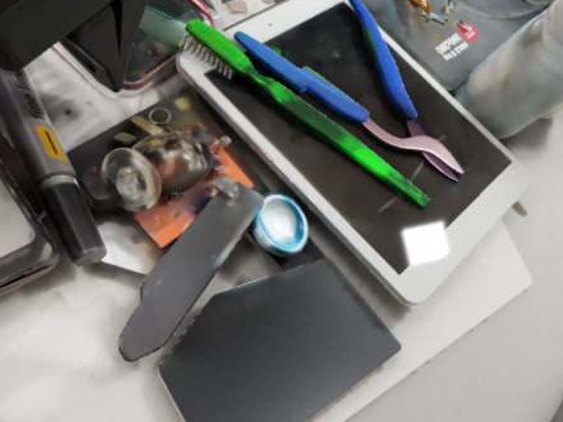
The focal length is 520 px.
The camera sees the dark grey cover at 282,322 at a depth of 26.8 centimetres.
The camera sees the white tablet at 366,217 at a depth of 28.7 centimetres.
The camera sees the blue handled pliers at 309,76 at a depth of 31.7 centimetres.
The camera sees the green brush at 272,90 at a depth of 30.4 centimetres.
The camera sees the spot at pixel 537,138 at a depth of 38.6 centimetres.
The camera sees the spot at pixel 58,134 at a depth of 29.0 centimetres.
Between the spot at pixel 470,389 and the spot at pixel 144,398, the object deeper in the scene is the spot at pixel 470,389.
